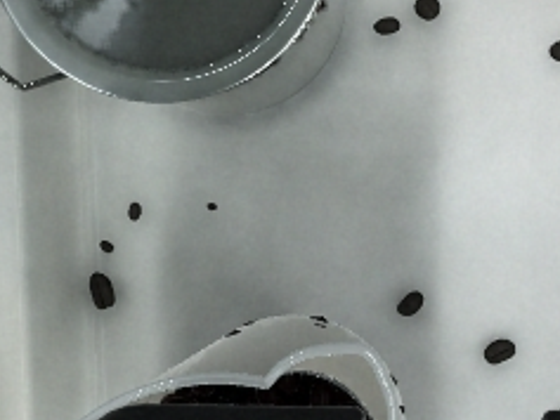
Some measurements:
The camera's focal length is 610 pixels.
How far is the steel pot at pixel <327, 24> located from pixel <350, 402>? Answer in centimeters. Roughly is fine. 12 cm.
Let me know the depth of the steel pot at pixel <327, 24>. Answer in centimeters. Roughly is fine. 21 cm.
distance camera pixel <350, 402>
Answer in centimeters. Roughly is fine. 17 cm.
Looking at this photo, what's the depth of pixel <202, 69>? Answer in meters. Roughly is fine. 0.19 m.
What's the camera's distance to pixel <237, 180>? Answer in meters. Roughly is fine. 0.25 m.
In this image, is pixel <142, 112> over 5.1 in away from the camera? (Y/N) Y.
